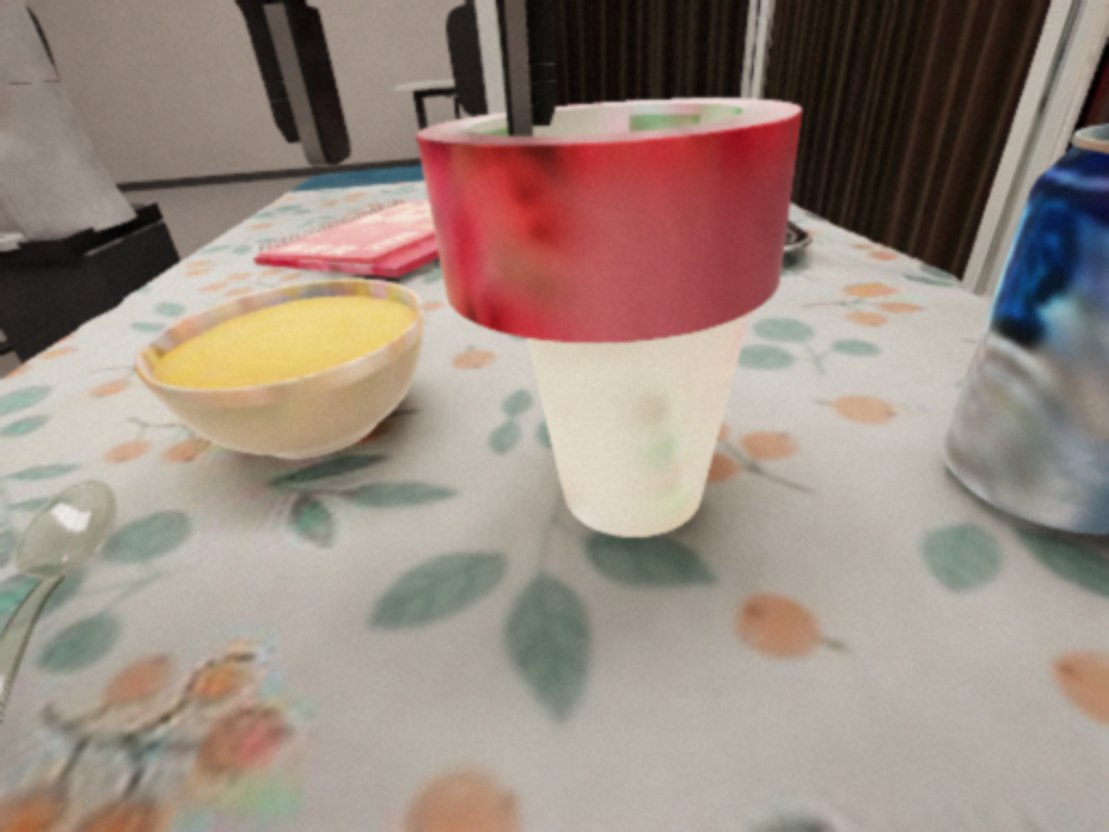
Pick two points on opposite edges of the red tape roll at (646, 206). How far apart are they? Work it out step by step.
Real size ≈ 9.2 cm
Edges: (435, 232), (788, 212)
Size in the image = sqrt((788 - 435)^2 + (232 - 212)^2) = 354 px
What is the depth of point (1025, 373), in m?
0.178
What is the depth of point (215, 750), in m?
0.148
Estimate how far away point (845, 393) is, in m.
0.273
